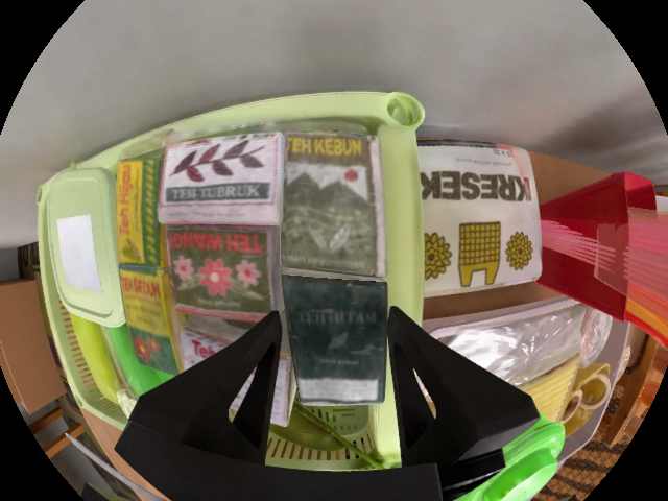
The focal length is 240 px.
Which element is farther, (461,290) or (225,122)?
(461,290)

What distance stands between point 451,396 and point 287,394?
0.104m

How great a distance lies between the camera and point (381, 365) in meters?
0.117

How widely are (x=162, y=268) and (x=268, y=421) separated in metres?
0.105

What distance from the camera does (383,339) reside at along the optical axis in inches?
4.59

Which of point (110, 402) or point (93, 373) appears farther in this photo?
point (110, 402)

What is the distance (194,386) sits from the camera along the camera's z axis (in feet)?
0.161

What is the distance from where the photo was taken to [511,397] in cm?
3.8

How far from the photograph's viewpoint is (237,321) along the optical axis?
5.58 inches

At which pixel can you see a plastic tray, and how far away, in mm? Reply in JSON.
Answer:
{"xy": [541, 306], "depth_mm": 149}

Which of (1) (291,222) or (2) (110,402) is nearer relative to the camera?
(1) (291,222)

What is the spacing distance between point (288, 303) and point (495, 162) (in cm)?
18.6

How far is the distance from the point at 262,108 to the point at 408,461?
0.181 meters

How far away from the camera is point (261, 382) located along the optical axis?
0.294 ft

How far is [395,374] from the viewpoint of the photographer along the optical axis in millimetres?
92

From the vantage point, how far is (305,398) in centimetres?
11.9

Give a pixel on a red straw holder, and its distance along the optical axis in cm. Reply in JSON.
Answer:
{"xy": [601, 203], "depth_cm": 9.6}

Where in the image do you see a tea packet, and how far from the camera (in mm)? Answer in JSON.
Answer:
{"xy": [327, 235], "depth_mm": 114}

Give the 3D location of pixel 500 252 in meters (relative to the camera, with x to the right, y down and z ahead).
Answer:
(0.137, 0.001, 0.168)

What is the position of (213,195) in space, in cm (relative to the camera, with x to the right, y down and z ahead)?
(-6.0, -2.7, 11.0)
